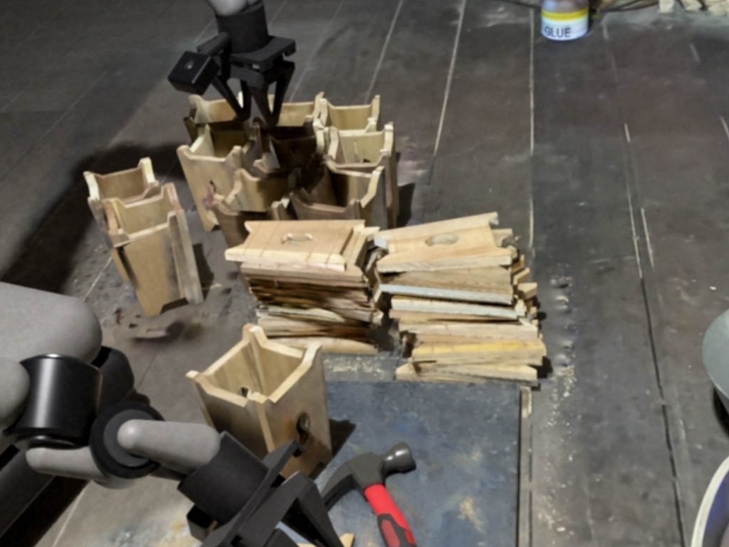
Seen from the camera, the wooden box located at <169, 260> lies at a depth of 122.5 cm.
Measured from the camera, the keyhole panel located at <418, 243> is 106.5 cm away.
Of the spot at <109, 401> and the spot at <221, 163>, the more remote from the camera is the spot at <221, 163>.
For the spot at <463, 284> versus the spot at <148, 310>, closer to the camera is the spot at <463, 284>.
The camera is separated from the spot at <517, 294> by 108.4 cm.
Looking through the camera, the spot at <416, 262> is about 103.4 cm away.
